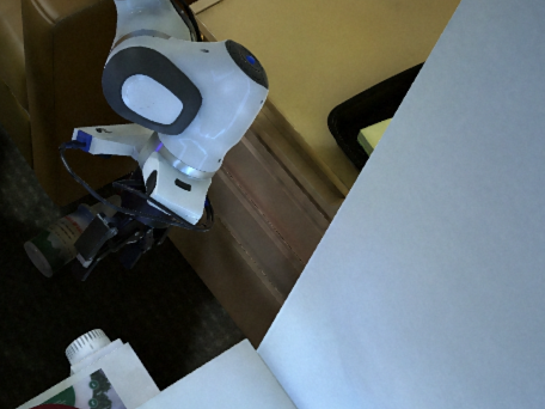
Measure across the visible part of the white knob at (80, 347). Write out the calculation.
True size ≈ 6.0 cm
Opposite edges: (66, 356), (105, 334)
Size in the image = √((105 − 66)² + (356 − 334)²) = 45 px
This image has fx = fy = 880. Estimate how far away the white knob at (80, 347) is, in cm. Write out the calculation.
Distance = focal length × true size / size in the image = 880 × 6.0 / 45 = 117.3 cm
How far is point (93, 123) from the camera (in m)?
1.624
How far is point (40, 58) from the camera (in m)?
1.405
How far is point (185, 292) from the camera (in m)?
1.887
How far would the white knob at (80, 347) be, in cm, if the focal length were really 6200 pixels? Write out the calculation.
Distance = focal length × true size / size in the image = 6200 × 6.0 / 45 = 826.7 cm
